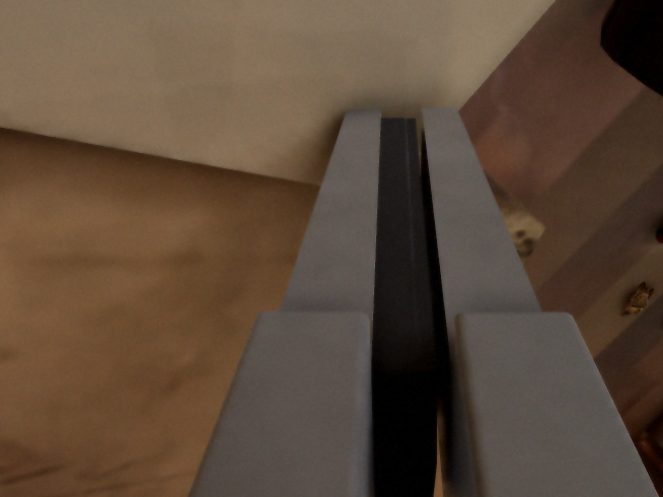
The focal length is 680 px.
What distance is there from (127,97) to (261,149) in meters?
0.02

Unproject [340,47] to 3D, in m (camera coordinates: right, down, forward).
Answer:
(0.001, -0.022, 0.073)

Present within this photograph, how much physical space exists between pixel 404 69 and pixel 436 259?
0.03 meters

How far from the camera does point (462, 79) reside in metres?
0.08

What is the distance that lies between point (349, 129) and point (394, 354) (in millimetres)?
38

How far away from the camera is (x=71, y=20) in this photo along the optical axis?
62 millimetres

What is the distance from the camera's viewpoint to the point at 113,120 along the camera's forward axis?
7.3 cm

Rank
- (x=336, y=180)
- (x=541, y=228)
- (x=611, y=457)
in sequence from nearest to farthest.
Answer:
(x=611, y=457) → (x=336, y=180) → (x=541, y=228)

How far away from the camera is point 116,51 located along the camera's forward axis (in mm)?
66

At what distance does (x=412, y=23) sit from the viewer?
0.07m

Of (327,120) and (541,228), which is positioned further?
(541,228)

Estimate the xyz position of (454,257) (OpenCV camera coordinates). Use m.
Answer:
(0.009, 0.001, 0.051)

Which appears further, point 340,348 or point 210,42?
point 210,42

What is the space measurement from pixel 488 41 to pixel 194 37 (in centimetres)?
3.4

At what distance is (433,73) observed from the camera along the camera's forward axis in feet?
0.27

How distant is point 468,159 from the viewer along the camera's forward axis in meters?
0.07

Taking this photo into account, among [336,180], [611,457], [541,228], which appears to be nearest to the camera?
[611,457]

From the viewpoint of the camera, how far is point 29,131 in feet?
0.23

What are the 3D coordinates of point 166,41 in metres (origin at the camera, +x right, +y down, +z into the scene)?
(-0.016, -0.020, 0.067)

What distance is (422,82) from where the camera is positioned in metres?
0.08

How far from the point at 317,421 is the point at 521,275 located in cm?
2.3

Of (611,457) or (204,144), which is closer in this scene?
(611,457)
